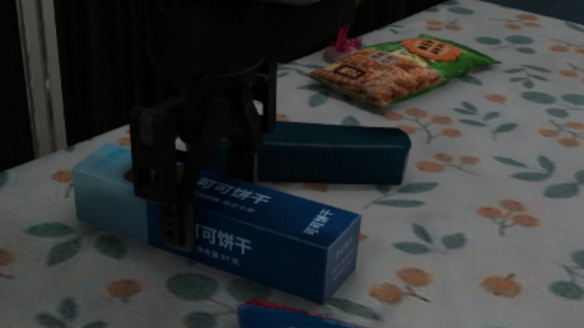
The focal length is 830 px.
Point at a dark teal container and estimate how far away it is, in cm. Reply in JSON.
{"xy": [333, 153], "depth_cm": 65.3}
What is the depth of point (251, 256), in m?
0.541
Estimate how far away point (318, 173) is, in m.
0.664
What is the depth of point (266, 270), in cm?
54.0
